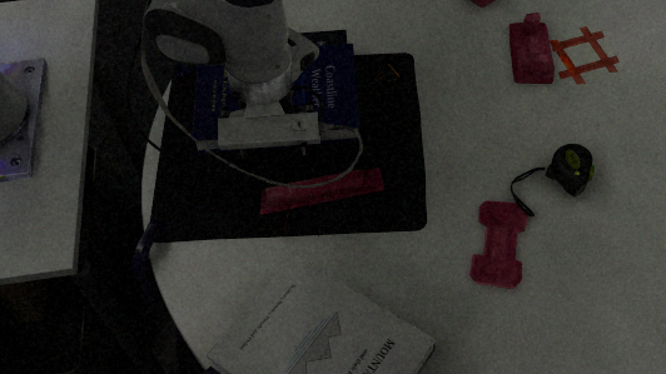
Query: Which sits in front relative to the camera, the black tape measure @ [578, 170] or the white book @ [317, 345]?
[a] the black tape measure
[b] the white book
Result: b
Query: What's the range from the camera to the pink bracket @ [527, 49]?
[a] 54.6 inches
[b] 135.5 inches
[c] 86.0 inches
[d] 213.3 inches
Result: a
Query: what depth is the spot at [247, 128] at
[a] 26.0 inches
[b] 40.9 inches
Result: b
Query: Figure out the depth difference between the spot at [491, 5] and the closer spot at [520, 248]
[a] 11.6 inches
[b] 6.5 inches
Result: a
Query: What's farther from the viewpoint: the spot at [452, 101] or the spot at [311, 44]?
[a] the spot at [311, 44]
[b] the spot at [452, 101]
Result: b
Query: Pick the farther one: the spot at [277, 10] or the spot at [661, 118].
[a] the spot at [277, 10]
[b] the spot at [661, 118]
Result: b
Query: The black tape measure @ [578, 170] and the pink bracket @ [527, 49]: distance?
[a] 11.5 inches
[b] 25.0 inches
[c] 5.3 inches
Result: a
